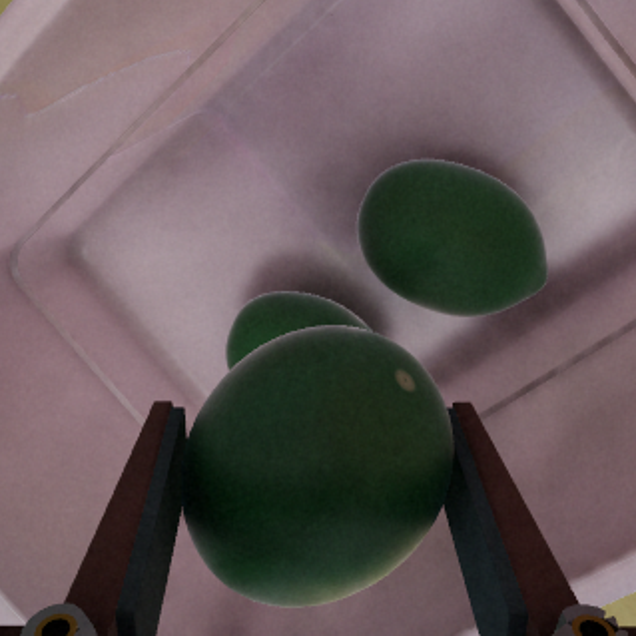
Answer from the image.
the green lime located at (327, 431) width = 6 centimeters
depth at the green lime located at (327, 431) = 14 centimeters
